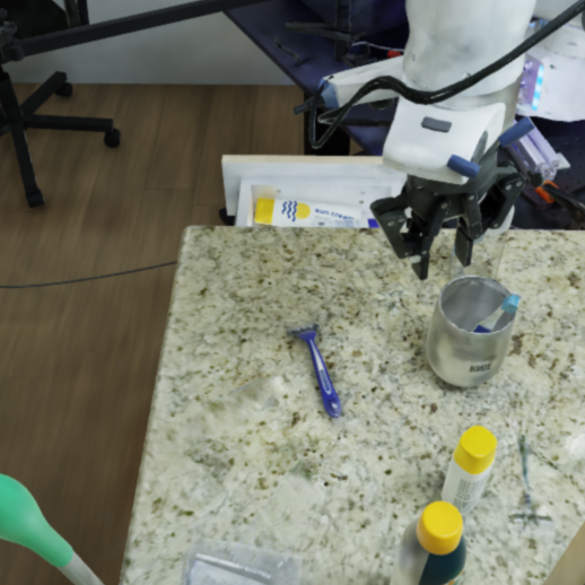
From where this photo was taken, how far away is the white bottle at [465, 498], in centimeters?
72.7 centimetres.

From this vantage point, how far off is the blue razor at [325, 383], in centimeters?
84.0 centimetres.

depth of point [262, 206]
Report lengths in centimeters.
116.9 centimetres.

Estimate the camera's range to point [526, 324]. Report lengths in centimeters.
90.8 centimetres.

